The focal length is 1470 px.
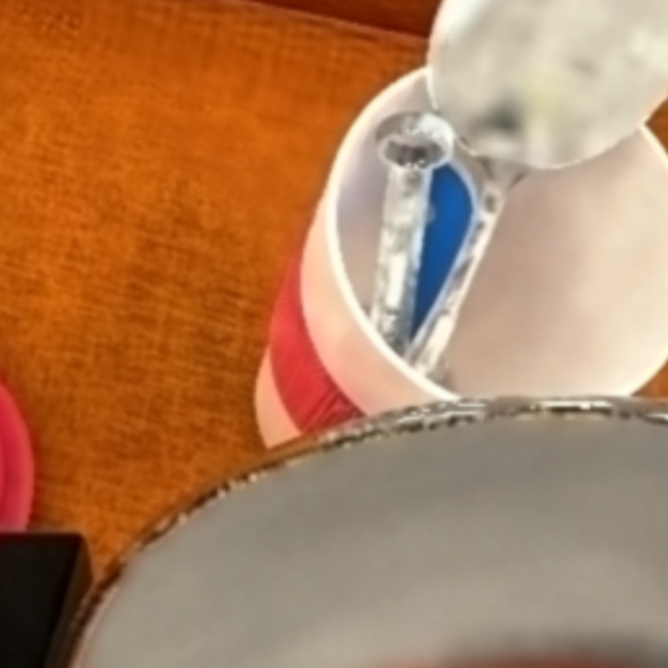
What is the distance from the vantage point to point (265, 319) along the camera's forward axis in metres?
0.496

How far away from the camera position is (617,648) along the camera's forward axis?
4.13 inches

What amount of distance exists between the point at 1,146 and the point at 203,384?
0.344ft

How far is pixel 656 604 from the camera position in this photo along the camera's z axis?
0.327 feet

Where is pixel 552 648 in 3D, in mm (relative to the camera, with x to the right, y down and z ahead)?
(16, 23, 106)

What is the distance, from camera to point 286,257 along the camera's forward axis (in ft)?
1.654

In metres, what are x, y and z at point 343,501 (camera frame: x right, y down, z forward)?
(0.001, 0.010, 0.085)

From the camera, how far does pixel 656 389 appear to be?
52.4cm

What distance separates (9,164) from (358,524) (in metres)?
0.424

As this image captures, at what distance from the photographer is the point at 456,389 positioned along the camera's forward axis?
1.616 ft

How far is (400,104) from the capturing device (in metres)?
0.350

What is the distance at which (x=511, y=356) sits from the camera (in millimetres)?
448

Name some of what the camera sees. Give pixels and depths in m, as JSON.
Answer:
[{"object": "wrench", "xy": [415, 200], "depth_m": 0.367}, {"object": "metal utensil", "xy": [583, 638], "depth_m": 0.105}]
